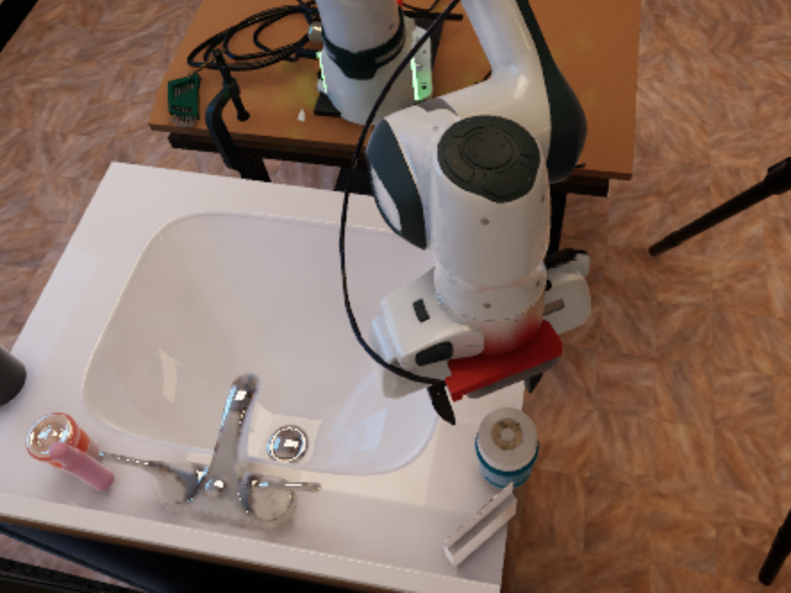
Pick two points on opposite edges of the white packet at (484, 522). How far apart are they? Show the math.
Actual size ≈ 8.6 cm
Opposite edges: (446, 556), (514, 496)
Apparent size = √((514 − 446)² + (556 − 496)²) = 91 px
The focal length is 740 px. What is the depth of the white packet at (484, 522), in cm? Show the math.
Depth = focal length × actual size ÷ apparent size = 740 × 8.6 ÷ 91 = 69.9 cm
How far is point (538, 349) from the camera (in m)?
0.586
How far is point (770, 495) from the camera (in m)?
1.574
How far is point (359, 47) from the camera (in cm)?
104.2
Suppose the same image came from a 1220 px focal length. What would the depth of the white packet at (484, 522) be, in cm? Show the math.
Depth = focal length × actual size ÷ apparent size = 1220 × 8.6 ÷ 91 = 115.3 cm
